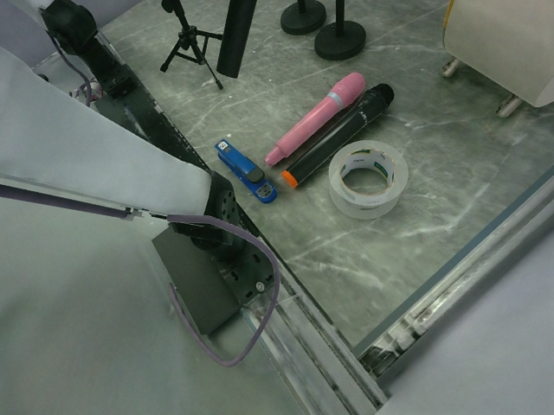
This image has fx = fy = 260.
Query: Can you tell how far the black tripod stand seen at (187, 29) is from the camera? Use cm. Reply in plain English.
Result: The depth is 53.4 cm.
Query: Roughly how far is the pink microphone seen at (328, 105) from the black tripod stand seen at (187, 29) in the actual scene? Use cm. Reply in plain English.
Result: Roughly 33.7 cm in a straight line.
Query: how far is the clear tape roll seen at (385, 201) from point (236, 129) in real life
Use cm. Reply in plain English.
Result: ~33.1 cm
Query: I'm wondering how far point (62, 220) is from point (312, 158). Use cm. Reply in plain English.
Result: ~52.3 cm
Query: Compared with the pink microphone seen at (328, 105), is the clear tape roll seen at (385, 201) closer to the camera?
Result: Yep.
